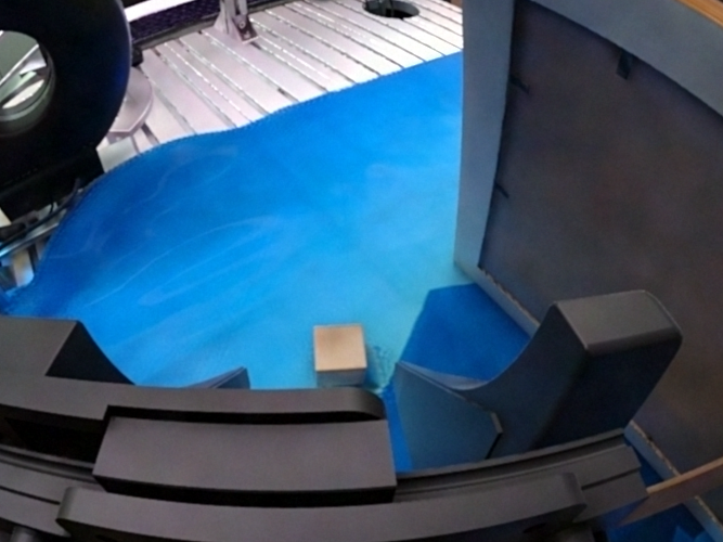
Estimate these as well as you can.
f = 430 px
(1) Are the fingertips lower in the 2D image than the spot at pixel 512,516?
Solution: No.
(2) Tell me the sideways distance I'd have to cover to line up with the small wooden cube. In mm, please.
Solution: Right: 9 mm.
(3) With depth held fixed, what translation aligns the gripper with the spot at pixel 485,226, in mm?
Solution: Right: 101 mm, up: 4 mm.
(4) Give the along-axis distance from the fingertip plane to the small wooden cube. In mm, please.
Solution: Approximately 58 mm.
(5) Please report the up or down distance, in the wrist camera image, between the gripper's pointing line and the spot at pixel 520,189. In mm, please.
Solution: Up: 46 mm.
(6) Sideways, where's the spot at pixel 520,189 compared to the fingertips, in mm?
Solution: Right: 99 mm.
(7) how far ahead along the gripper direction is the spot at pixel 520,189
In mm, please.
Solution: Approximately 68 mm.
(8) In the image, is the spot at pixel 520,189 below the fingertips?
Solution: No.
